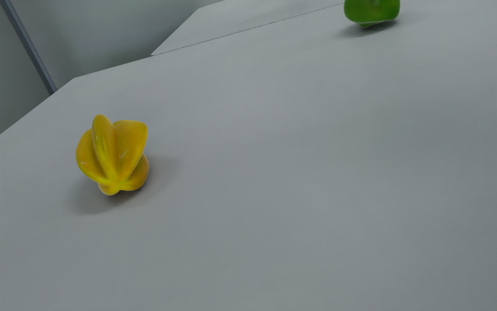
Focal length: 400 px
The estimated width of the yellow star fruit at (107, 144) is 0.07 meters.
